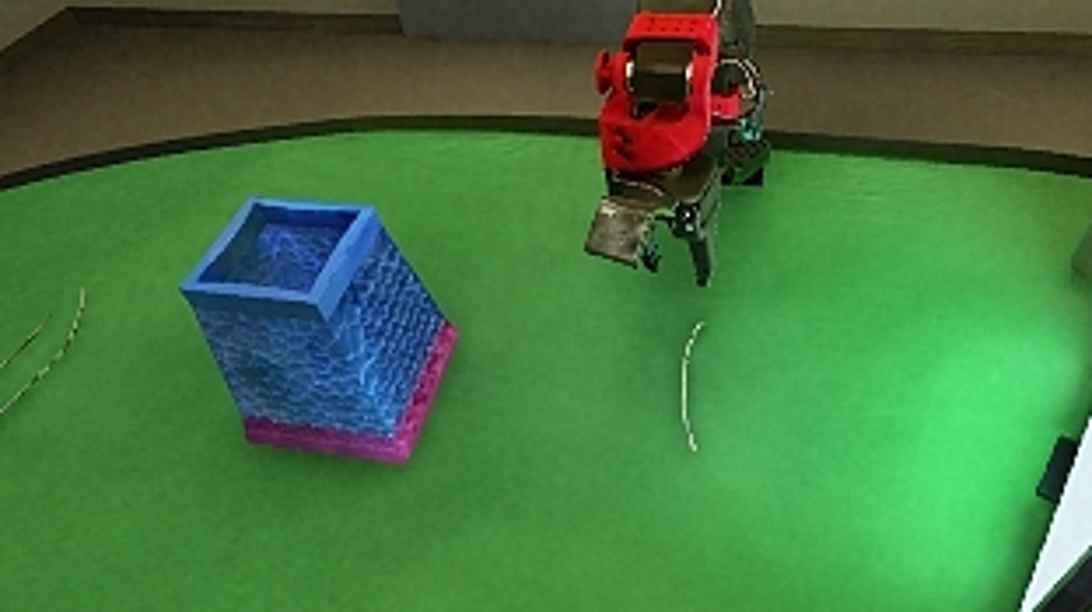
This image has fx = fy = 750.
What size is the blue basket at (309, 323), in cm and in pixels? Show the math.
True size ≈ 19.5 cm
Opposite edges: (192, 308), (454, 344)
Apparent size = √((454 - 192)² + (344 - 308)²) = 264 px
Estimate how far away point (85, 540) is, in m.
0.51
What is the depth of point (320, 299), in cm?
43.9
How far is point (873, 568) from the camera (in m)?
0.46
